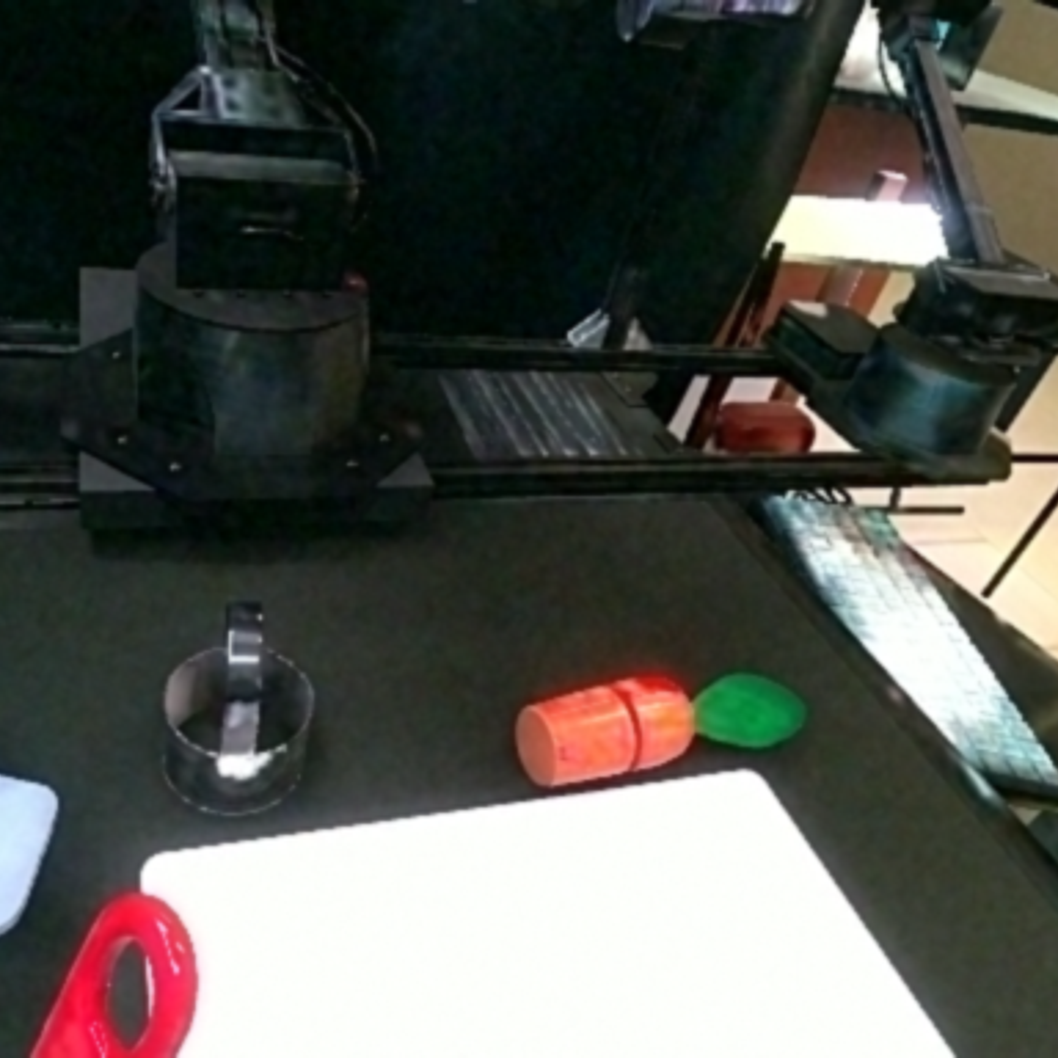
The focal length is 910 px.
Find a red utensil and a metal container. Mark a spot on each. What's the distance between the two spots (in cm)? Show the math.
Red utensil: pixel (158, 921), depth ≈ 13.3 cm
Metal container: pixel (213, 786), depth ≈ 34.6 cm
Offset across the image ≈ 5.5 cm
Depth offset = 34.6 - 13.3 = 21.3 cm
Total distance = sqrt(offset across the image^2 + depth offset^2) = sqrt(5.5^2 + 21.3^2) = 22.0 cm
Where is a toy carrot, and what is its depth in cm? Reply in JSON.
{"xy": [665, 712], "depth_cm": 39.1}
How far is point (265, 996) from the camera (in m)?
0.297
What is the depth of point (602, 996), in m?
0.317
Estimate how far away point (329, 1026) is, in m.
0.293
